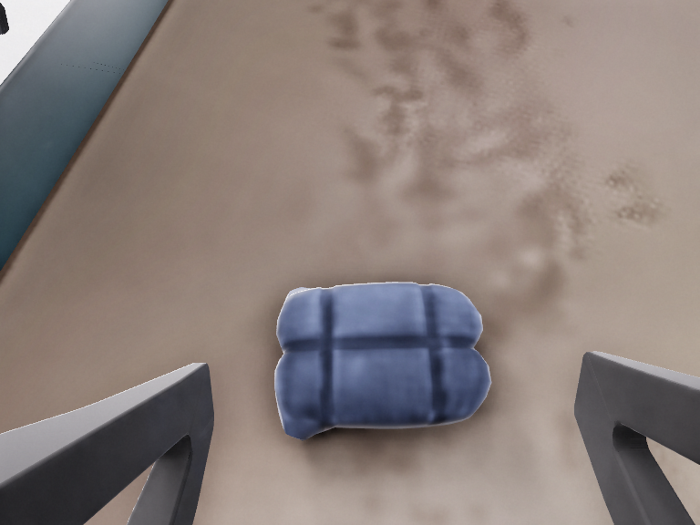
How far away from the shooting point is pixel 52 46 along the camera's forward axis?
196 mm

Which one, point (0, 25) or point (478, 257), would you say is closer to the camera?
point (478, 257)

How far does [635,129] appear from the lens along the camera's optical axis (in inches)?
6.86

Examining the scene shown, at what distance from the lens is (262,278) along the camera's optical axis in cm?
14.8

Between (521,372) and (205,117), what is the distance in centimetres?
12.5

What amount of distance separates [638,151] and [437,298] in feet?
0.301

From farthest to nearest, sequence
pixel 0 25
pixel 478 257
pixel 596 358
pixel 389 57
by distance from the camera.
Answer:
pixel 0 25 > pixel 389 57 > pixel 478 257 > pixel 596 358

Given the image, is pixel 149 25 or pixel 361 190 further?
pixel 149 25

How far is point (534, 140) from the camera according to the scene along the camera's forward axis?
172 mm

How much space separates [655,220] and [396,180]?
77 millimetres

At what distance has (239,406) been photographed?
13.1cm

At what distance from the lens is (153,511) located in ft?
0.279

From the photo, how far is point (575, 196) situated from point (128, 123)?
143 mm

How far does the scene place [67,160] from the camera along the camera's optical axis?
171mm

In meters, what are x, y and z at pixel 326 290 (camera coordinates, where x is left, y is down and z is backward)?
(0.006, 0.007, -0.133)

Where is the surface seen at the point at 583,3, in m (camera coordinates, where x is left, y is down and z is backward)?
(-0.090, -0.099, -0.205)

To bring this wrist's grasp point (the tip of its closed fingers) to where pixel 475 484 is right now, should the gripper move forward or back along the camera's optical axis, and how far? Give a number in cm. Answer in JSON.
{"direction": "forward", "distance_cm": 1.8}

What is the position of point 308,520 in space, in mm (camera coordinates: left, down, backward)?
(9, 57, -119)

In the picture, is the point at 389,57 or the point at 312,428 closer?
the point at 312,428

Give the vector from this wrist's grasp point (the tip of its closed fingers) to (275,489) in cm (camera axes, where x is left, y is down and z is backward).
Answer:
(2.5, 2.7, -1.7)

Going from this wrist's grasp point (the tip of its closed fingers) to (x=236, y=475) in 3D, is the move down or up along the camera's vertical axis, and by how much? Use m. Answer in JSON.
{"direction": "down", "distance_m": 0.025}

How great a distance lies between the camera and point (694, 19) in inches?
7.92

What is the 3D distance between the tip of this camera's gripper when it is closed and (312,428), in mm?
27

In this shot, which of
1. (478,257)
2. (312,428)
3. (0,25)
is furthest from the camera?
(0,25)

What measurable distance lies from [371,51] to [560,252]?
98mm

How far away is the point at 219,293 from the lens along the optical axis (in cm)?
14.5

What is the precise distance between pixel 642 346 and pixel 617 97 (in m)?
0.090
